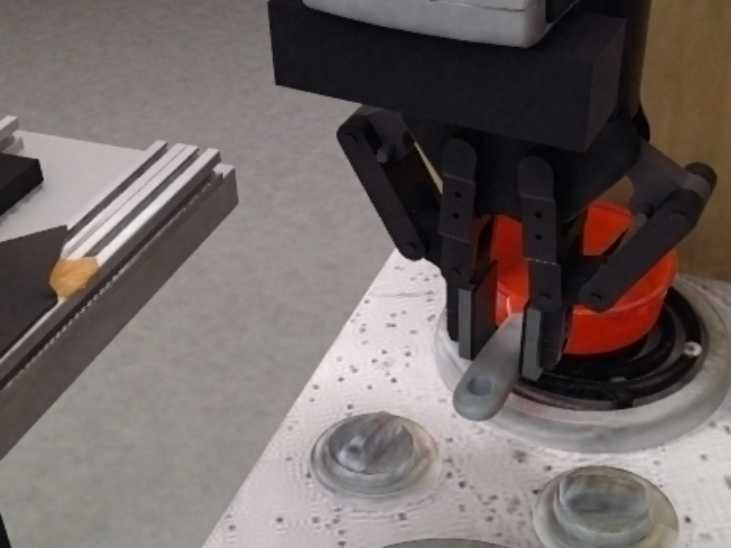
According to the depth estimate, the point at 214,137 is 202.2 centimeters from the camera.
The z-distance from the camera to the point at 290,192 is 184.9 centimeters.
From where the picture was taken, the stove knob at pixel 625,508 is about 42.3 centimeters away.
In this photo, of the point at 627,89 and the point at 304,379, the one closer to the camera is the point at 627,89.
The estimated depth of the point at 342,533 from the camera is 43.4 centimeters.
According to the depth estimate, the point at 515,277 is 52.7 centimeters from the camera.
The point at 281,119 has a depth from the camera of 207.3 centimeters.
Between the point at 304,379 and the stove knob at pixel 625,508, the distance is 104.4 centimeters.
